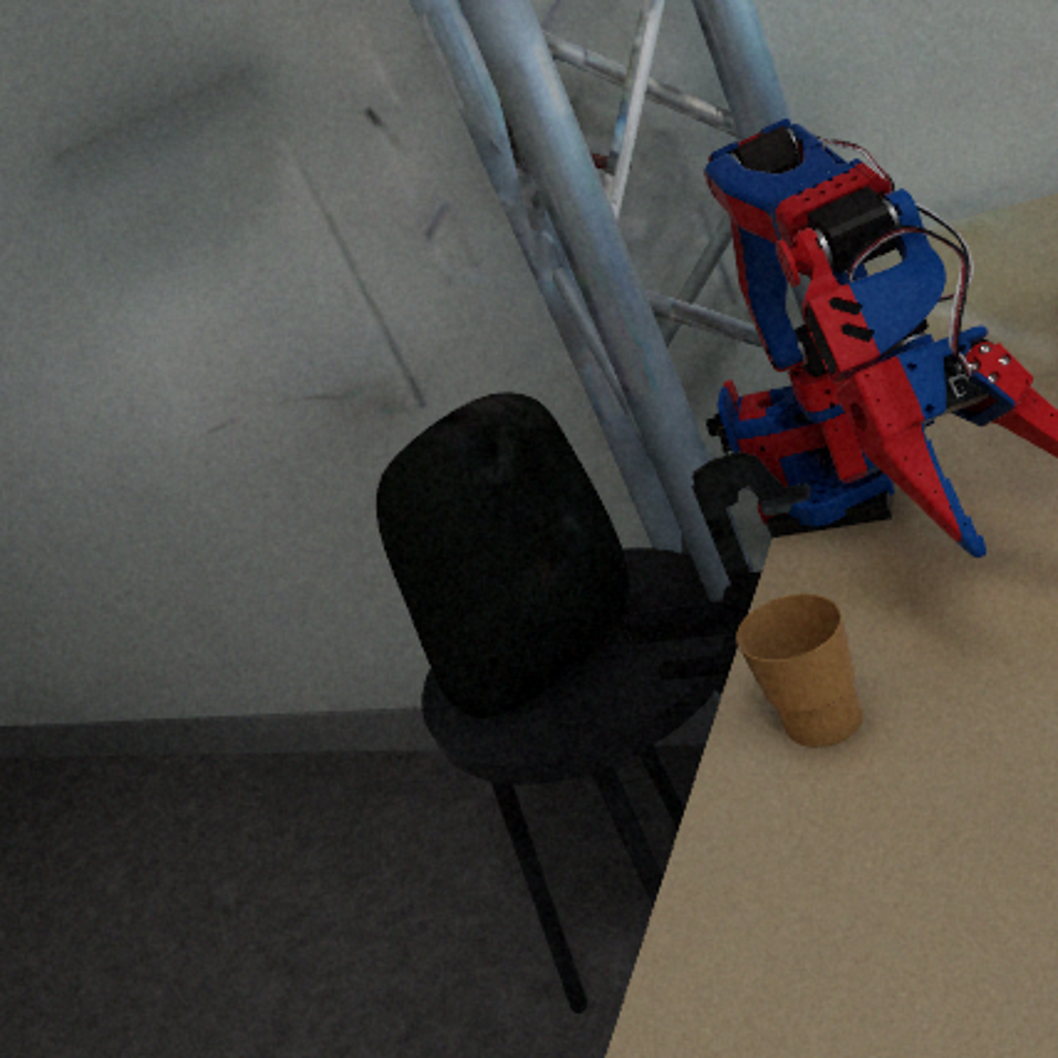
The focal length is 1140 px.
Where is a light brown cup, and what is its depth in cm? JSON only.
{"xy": [784, 667], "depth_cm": 57.4}
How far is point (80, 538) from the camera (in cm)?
212.7
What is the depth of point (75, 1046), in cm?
179.4
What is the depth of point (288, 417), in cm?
171.9
